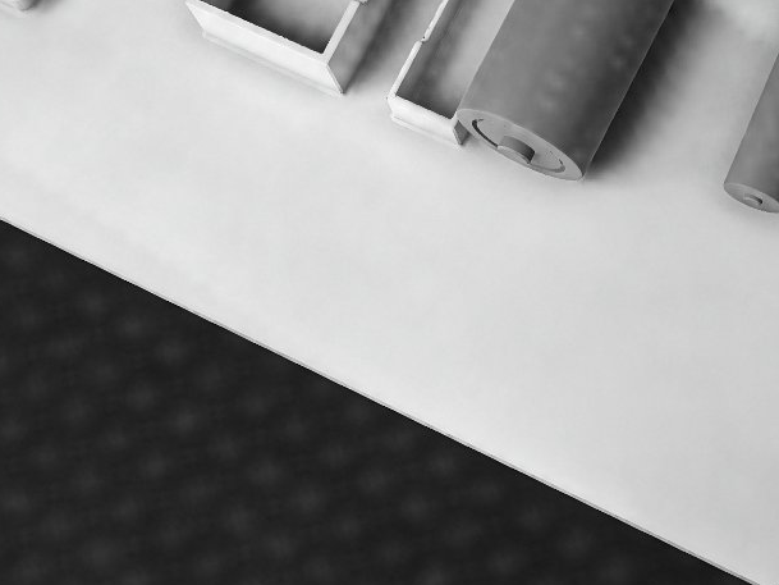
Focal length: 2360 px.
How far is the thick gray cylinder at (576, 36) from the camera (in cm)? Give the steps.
Actual size ≈ 3.2 cm
Edge pixels: (512, 3), (639, 68)
Apparent size = √((639 − 512)² + (68 − 3)²) = 143 px
Distance from the camera = focal length × actual size ÷ apparent size = 2360 × 3.2 ÷ 143 = 52.8 cm
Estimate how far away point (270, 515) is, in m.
0.547
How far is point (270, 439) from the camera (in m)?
0.552
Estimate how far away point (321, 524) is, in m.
0.545
